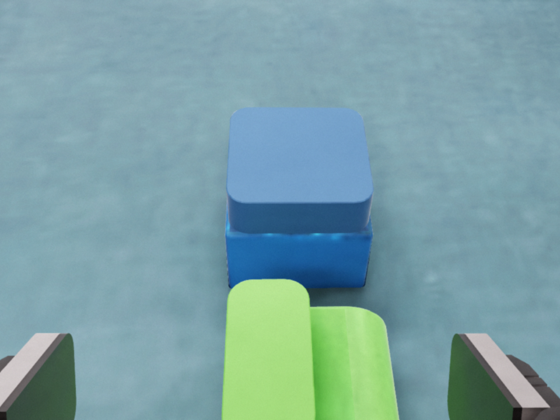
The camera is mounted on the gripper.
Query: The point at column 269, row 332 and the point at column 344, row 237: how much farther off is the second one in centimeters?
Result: 5.5
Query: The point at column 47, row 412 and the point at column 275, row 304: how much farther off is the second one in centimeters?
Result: 9.8
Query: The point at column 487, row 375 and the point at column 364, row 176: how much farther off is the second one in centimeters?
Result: 14.7
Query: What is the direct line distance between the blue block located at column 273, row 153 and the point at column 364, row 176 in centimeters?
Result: 4.0
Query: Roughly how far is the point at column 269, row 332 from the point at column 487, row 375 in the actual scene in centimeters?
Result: 10.6
